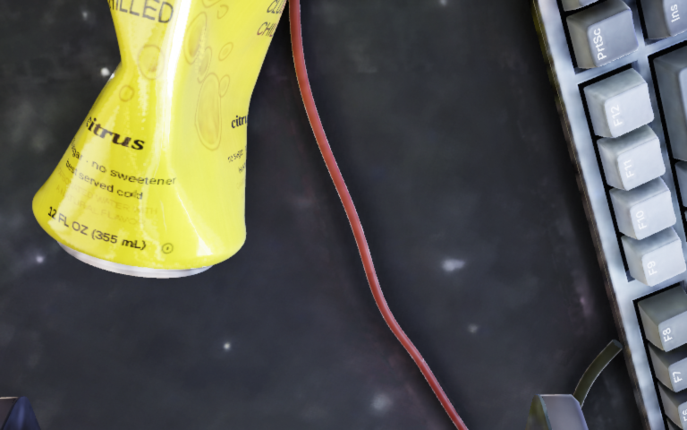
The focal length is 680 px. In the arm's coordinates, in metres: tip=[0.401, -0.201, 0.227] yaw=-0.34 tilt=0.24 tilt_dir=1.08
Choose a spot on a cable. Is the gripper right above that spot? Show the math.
Cable: at (597, 367)
Going straight down, the gripper lands at: (301, 164)
Offset right in the image ≈ 0.118 m
Offset up in the image ≈ -0.082 m
Image right, in the arm's axes = (cos(yaw), sin(yaw)) = (cos(-0.34), sin(-0.34)) = (0.943, -0.333)
Image up, in the arm's axes = (-sin(yaw), cos(yaw)) = (0.333, 0.943)
Move = offset right * image right + offset up * image up = 0.118 * (0.943, -0.333) + (-0.082) * (0.333, 0.943) = (0.084, -0.117) m
Target = tip + move = (0.401, -0.201) + (0.084, -0.117) = (0.485, -0.318) m
Length of the move = sqrt(0.084^2 + (-0.117)^2) = 0.144 m
Lined up (within 0.02 m)? 0.144 >= 0.02, so no
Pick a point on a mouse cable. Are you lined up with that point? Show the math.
Mouse cable: at (350, 210)
Going straight down, the gripper lands at: (301, 164)
Offset right in the image ≈ 0.018 m
Offset up in the image ≈ -0.014 m
Image right, in the arm's axes = (cos(yaw), sin(yaw)) = (cos(-0.34), sin(-0.34)) = (0.943, -0.333)
Image up, in the arm's axes = (-sin(yaw), cos(yaw)) = (0.333, 0.943)
Move = offset right * image right + offset up * image up = 0.018 * (0.943, -0.333) + (-0.014) * (0.333, 0.943) = (0.012, -0.019) m
Target = tip + move = (0.401, -0.201) + (0.012, -0.019) = (0.413, -0.220) m
Length of the move = sqrt(0.012^2 + (-0.019)^2) = 0.022 m
Lined up (within 0.02 m)? 0.022 >= 0.02, so no
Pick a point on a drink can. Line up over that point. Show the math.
Drink can: at (166, 141)
Going straight down, the gripper lands at: (301, 164)
Offset right in the image ≈ -0.032 m
Offset up in the image ≈ 0.030 m
Image right, in the arm's axes = (cos(yaw), sin(yaw)) = (cos(-0.34), sin(-0.34)) = (0.943, -0.333)
Image up, in the arm's axes = (-sin(yaw), cos(yaw)) = (0.333, 0.943)
Move = offset right * image right + offset up * image up = -0.032 * (0.943, -0.333) + 0.030 * (0.333, 0.943) = (-0.020, 0.039) m
Target = tip + move = (0.401, -0.201) + (-0.020, 0.039) = (0.381, -0.162) m
Length of the move = sqrt((-0.020)^2 + 0.039^2) = 0.044 m
Lined up already (within 0.02 m)? 0.044 >= 0.02, so no
